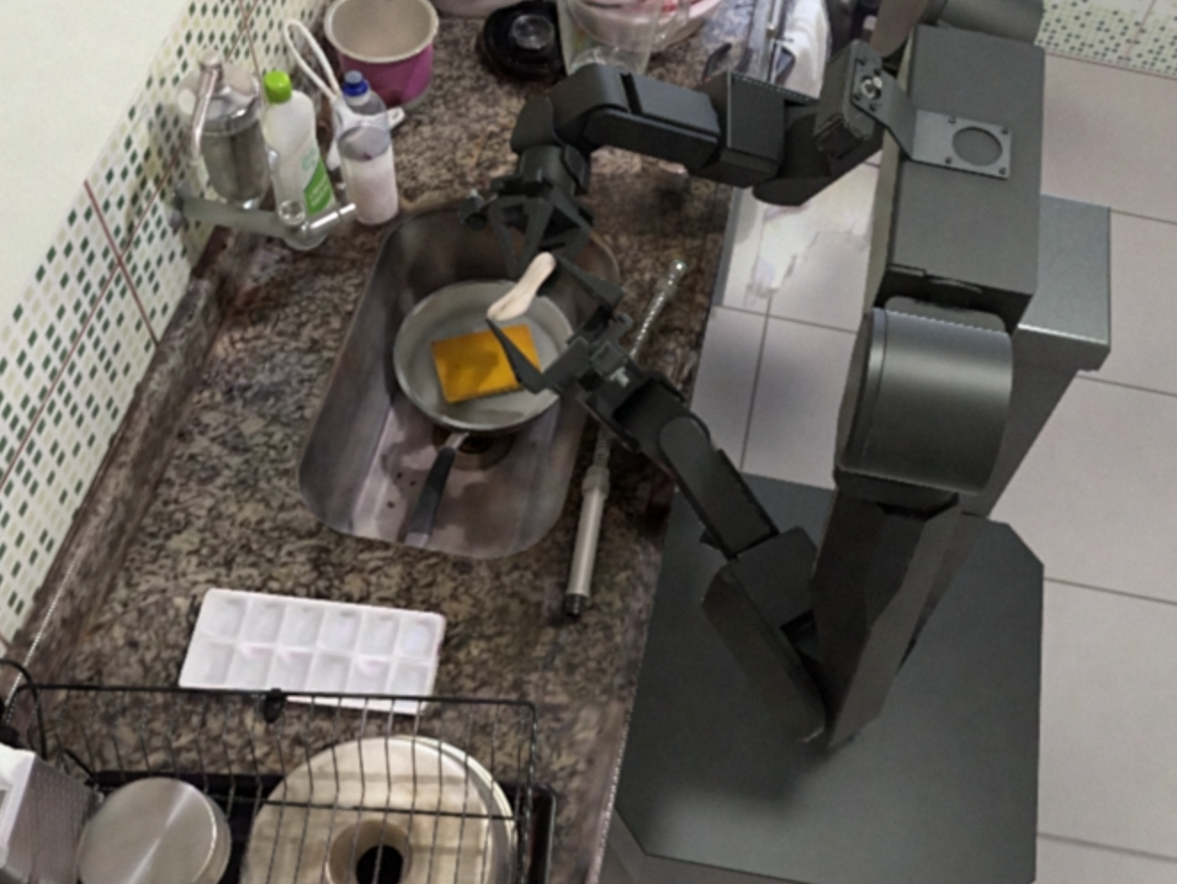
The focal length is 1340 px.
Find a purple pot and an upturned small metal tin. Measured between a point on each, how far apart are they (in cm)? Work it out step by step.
Purple pot: pixel (383, 18), depth ~ 161.9 cm
Upturned small metal tin: pixel (148, 831), depth ~ 94.4 cm
Gap in the image plane ~ 72.9 cm
Depth gap = 161.9 - 94.4 = 67.5 cm
Straight-line distance = sqrt(gap in the image plane**2 + depth gap**2) = sqrt(72.9**2 + 67.5**2) = 99.4 cm
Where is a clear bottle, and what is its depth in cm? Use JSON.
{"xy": [357, 129], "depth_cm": 139.0}
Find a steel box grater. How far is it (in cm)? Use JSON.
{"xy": [27, 817], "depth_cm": 85.7}
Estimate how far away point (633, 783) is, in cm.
187.1
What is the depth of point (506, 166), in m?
1.601
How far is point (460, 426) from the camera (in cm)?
151.9
